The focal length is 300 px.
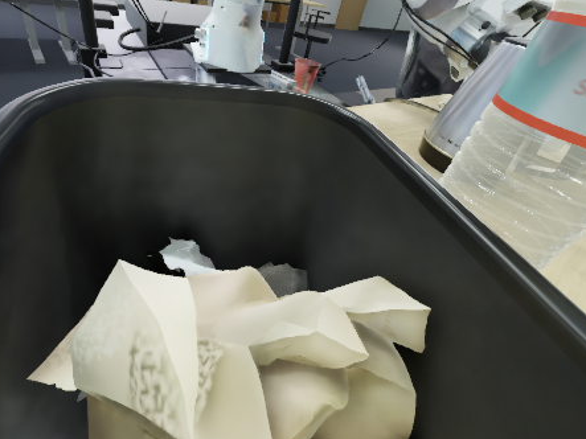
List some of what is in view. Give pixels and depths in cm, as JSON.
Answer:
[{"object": "crumpled brown paper", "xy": [324, 388], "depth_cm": 7.0}]

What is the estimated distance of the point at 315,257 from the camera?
15.8cm

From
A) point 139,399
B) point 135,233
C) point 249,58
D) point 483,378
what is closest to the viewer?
point 139,399

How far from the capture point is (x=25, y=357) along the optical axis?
0.260 feet

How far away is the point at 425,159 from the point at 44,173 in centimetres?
50.3

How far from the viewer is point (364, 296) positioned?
3.89 inches

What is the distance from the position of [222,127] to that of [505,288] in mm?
111

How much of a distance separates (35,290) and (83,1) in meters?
0.889

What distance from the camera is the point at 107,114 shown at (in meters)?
0.102

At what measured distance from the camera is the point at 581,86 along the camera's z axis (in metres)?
0.112

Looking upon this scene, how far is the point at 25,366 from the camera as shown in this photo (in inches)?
3.12

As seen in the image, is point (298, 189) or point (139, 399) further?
point (298, 189)

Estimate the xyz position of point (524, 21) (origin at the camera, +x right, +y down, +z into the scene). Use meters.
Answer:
(0.398, -0.363, 0.523)

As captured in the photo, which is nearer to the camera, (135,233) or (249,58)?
(135,233)

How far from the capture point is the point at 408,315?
0.090m

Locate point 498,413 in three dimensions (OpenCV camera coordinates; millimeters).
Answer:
(45, 42, 83)

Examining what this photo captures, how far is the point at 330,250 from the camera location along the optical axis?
0.475 ft

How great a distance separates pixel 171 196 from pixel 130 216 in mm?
22
